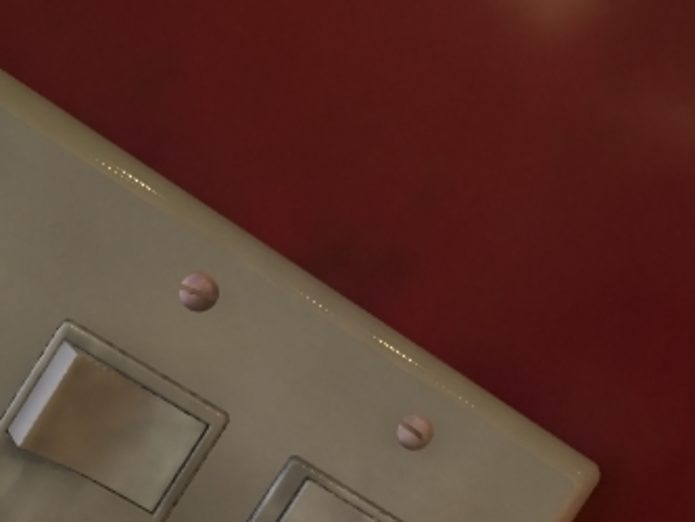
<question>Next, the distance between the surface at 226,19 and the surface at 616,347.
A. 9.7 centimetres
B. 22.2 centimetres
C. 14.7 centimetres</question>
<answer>A</answer>
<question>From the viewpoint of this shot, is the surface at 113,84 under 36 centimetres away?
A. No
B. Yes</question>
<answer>B</answer>
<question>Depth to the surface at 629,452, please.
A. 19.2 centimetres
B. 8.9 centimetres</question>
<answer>A</answer>
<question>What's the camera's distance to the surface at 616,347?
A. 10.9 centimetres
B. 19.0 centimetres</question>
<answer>B</answer>
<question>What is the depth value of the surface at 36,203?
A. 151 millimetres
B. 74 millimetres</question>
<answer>A</answer>
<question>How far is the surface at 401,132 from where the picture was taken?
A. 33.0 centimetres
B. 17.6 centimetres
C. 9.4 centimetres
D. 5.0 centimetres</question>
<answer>B</answer>
